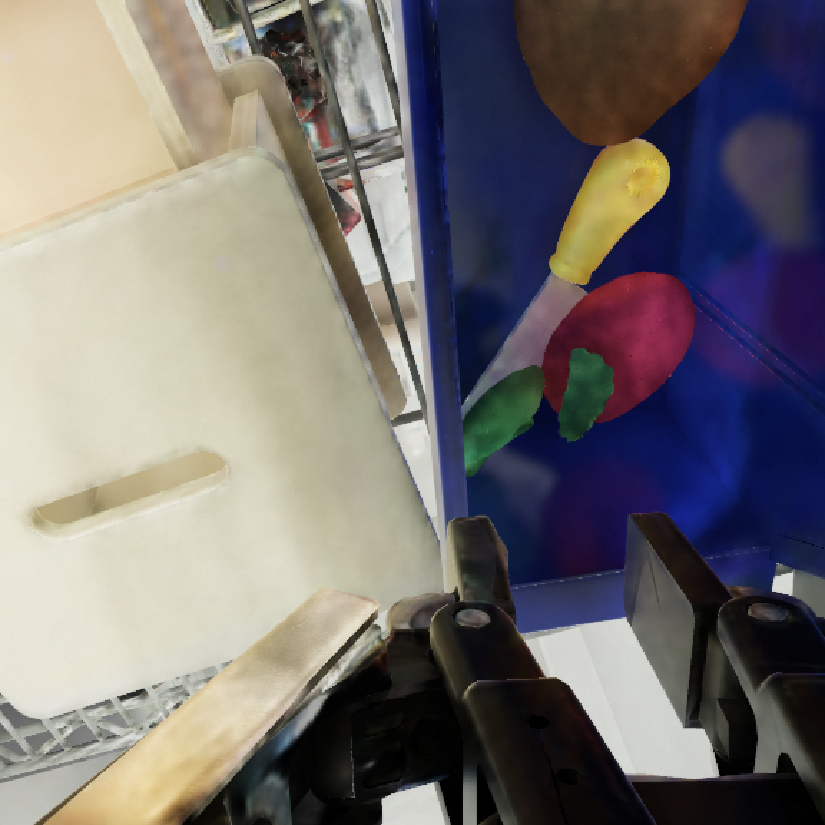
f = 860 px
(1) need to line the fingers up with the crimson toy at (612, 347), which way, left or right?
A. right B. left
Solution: A
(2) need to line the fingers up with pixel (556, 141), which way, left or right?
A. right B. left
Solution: A
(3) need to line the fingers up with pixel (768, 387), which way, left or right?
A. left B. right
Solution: B
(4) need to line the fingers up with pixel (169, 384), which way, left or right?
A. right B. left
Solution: B
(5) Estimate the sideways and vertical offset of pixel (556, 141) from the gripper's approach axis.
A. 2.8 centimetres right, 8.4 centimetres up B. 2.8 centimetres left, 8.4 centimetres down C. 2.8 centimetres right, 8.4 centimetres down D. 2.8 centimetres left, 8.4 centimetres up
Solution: A
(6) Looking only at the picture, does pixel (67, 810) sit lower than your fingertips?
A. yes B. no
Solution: A
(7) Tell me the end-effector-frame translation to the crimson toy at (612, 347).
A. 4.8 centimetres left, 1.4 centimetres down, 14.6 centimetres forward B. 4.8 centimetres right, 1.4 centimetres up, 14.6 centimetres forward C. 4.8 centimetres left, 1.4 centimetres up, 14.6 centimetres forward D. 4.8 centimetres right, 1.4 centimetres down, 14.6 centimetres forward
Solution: B
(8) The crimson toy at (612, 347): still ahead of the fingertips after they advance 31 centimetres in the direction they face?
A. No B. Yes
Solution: A
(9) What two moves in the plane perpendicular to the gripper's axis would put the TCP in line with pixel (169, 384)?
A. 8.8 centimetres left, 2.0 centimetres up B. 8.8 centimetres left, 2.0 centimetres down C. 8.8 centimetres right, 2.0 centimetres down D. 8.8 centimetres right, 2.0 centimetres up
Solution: A
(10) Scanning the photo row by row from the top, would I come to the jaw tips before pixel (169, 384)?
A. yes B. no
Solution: B
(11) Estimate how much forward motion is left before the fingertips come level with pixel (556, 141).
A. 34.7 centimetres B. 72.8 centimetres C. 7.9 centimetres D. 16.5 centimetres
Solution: D
